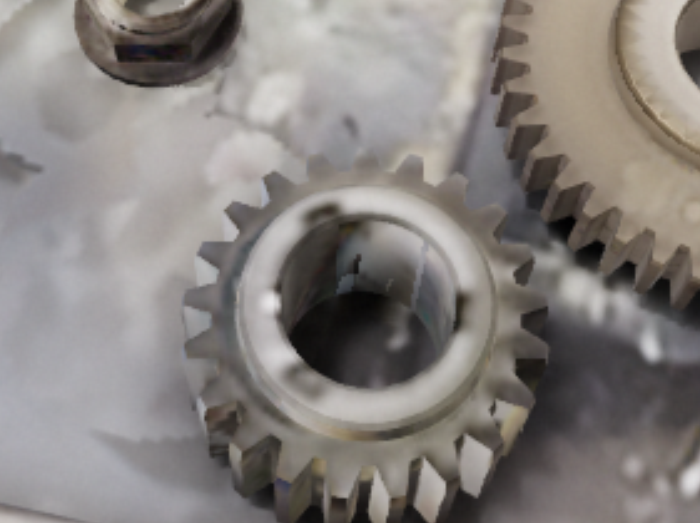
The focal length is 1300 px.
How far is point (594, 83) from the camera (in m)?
0.155
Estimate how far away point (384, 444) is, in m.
0.126
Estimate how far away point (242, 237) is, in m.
0.136
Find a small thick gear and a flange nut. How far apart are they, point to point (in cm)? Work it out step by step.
Small thick gear: at (317, 240), depth ≈ 13.5 cm
Flange nut: at (178, 53), depth ≈ 16.4 cm
Difference across the image ≈ 2.8 cm
Depth difference = 16.4 - 13.5 = 2.9 cm
Straight-line distance = √(difference across the image² + depth difference²) = √(2.8² + 2.9²) = 4.0 cm
